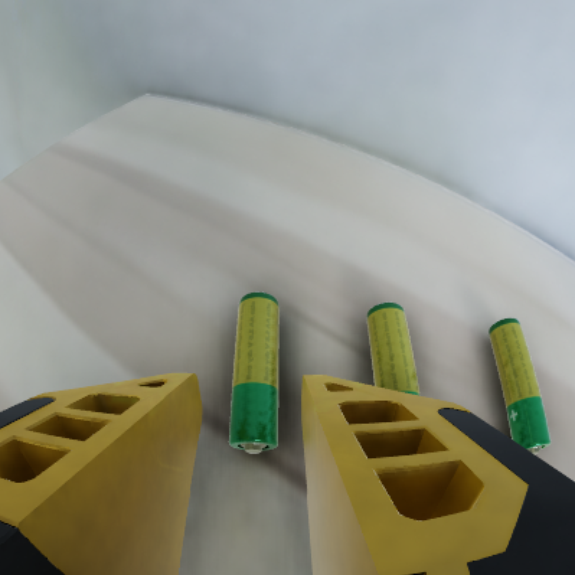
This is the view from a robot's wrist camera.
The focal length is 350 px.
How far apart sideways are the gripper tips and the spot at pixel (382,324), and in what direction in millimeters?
right 40 millimeters
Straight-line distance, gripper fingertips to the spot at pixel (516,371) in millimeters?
90 millimeters
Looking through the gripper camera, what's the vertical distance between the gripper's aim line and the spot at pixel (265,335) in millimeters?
up 2 millimeters
